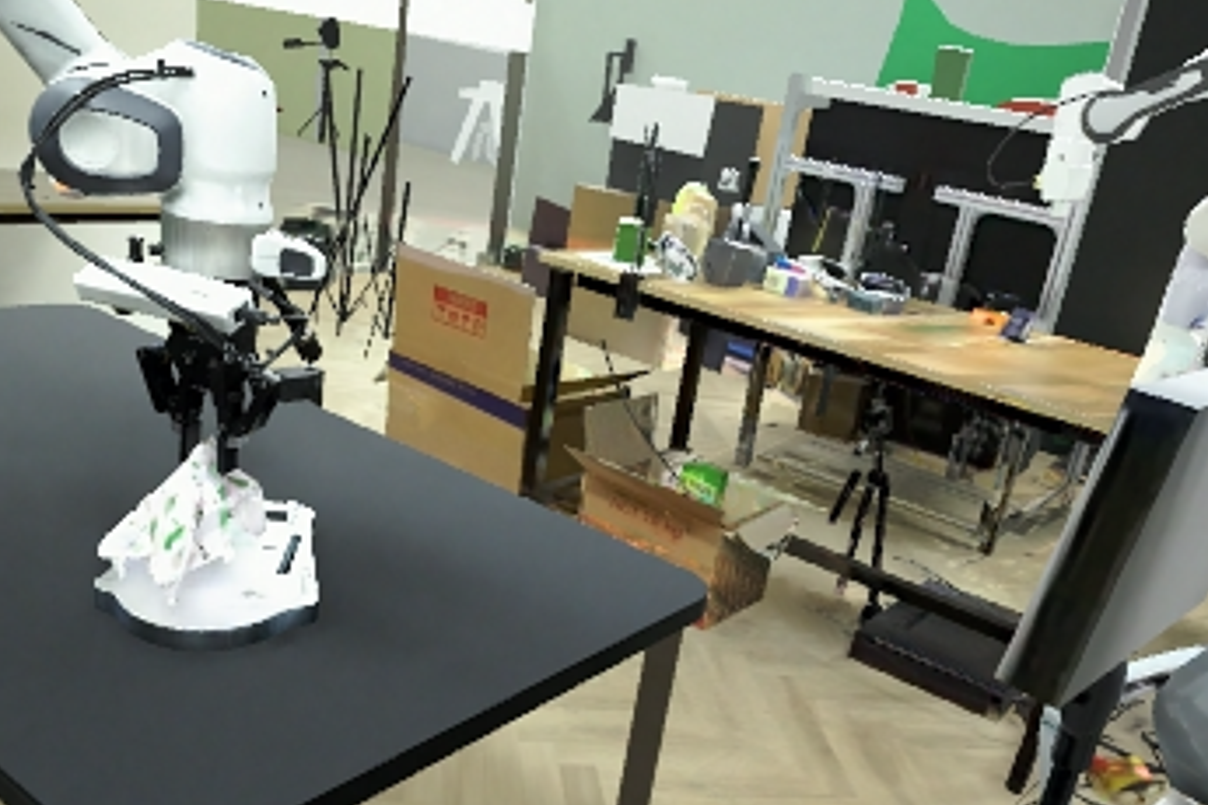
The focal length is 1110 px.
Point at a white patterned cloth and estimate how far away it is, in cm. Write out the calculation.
Position in the image: (225, 495)
Edge pixels: (152, 493), (215, 556)
Apparent size = sqrt((215 - 152)^2 + (556 - 493)^2) = 89 px
Real size ≈ 7.8 cm
Depth = focal length * real size / apparent size = 1110 * 7.8 / 89 = 97.3 cm
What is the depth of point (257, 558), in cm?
106.5
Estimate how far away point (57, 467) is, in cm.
123.6
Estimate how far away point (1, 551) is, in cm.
104.1
